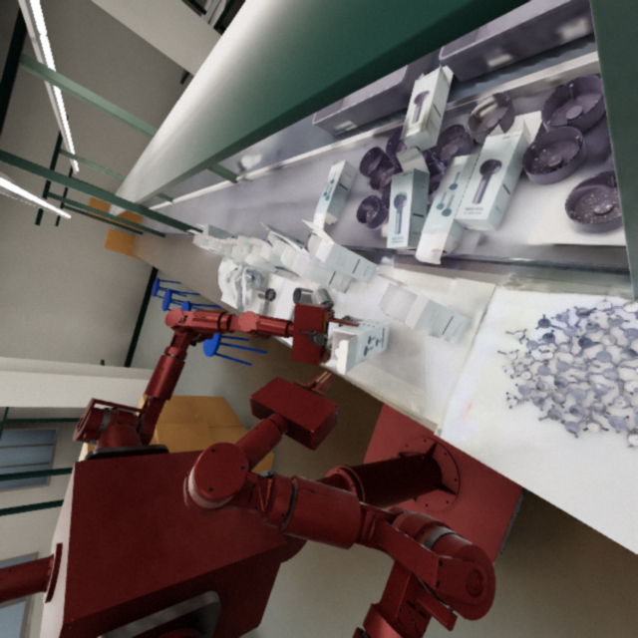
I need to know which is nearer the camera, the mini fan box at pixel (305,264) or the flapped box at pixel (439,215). The flapped box, by the look of it.
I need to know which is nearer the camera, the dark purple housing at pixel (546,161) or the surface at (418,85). The dark purple housing at pixel (546,161), by the look of it.
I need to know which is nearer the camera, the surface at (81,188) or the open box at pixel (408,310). The open box at pixel (408,310), by the look of it.
